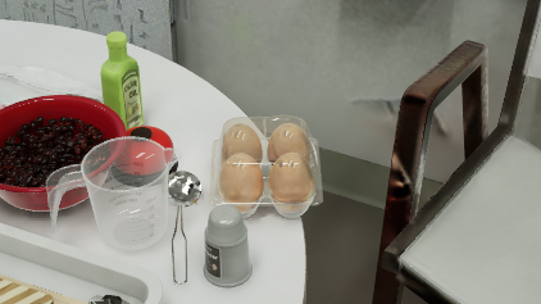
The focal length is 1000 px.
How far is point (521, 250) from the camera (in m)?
1.41
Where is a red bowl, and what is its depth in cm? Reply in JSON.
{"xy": [112, 123], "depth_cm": 104.6}
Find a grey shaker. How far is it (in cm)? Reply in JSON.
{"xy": [231, 228], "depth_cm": 88.1}
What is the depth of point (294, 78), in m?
2.04
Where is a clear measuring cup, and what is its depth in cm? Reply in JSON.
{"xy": [118, 185], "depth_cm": 98.7}
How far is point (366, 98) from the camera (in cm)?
197.6
